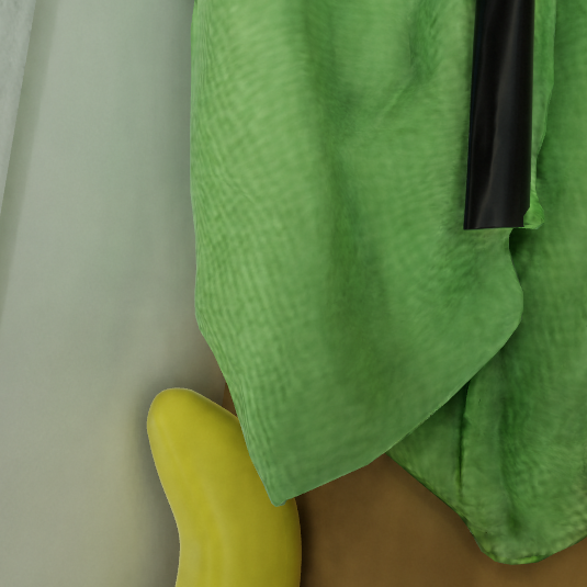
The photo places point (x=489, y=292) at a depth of 19 cm.
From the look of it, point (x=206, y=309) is 19 cm from the camera.
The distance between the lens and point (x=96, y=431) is 21 cm.
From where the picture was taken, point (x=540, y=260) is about 20 cm away.
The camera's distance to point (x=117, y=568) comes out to 22 cm.
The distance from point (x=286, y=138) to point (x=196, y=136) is 2 cm.
